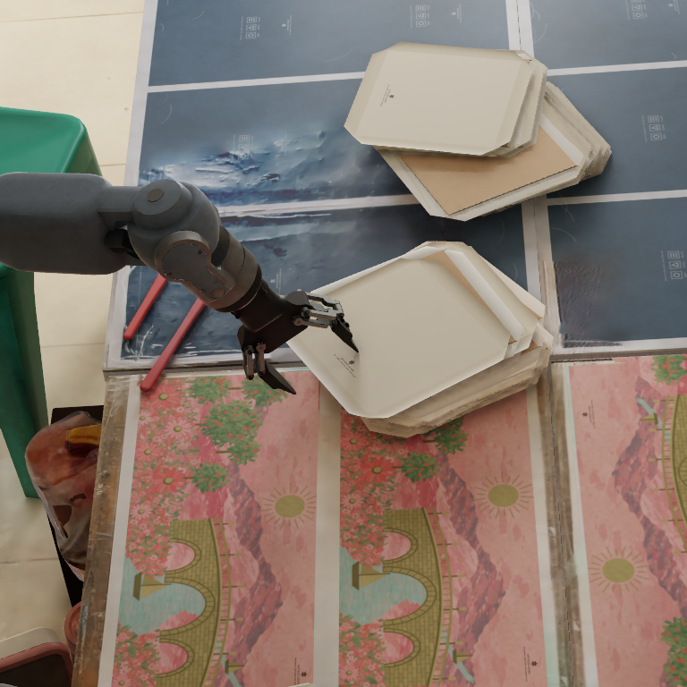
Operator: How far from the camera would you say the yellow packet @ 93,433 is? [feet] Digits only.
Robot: 9.3
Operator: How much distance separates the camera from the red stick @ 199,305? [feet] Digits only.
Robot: 8.9
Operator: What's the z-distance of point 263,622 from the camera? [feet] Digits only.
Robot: 7.7
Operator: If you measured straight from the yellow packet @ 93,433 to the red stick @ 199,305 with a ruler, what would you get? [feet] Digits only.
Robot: 0.8
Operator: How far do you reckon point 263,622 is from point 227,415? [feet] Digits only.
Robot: 1.0
